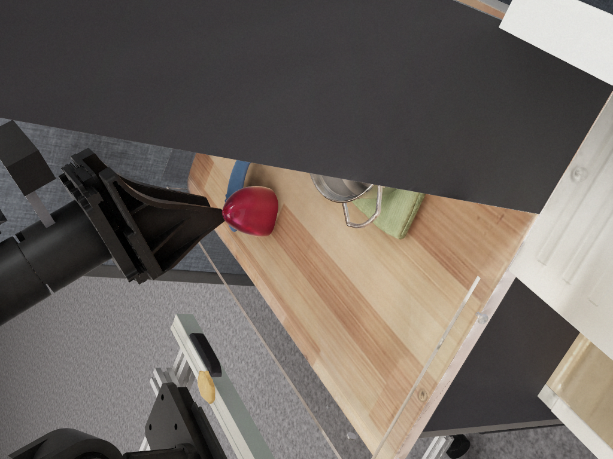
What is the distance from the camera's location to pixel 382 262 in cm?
50.5

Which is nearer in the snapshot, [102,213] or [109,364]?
[102,213]

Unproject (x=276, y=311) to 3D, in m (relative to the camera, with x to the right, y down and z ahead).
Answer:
(-0.025, 0.069, 0.605)

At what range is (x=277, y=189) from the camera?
0.621m

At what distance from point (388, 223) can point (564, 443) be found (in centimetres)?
71.0

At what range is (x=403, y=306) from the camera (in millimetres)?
483

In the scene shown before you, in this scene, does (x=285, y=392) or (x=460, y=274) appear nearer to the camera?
(x=460, y=274)

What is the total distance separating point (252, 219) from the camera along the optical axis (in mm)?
605

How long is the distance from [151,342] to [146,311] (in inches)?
4.00

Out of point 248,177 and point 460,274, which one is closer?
point 460,274

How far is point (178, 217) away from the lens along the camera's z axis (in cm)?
61.3

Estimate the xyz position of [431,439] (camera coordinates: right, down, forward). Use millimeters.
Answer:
(216, 364, 1249)

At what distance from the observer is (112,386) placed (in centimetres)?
240.4

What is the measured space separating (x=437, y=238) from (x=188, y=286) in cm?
163.4

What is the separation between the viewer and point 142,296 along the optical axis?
2280 mm

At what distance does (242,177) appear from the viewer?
642mm

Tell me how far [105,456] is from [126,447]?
5.945 ft
